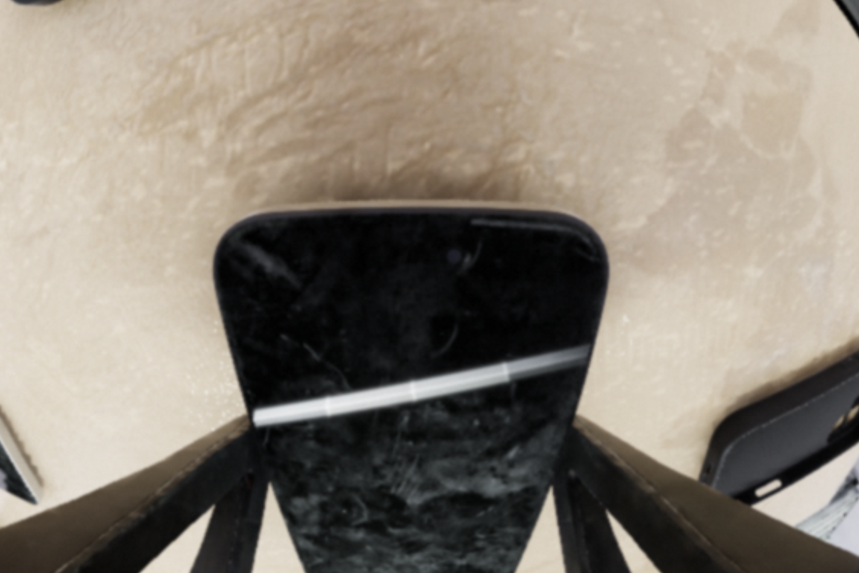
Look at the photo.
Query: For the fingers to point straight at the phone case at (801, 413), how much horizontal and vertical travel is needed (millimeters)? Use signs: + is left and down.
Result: [-190, +22]
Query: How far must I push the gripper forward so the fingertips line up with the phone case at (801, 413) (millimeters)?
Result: 26
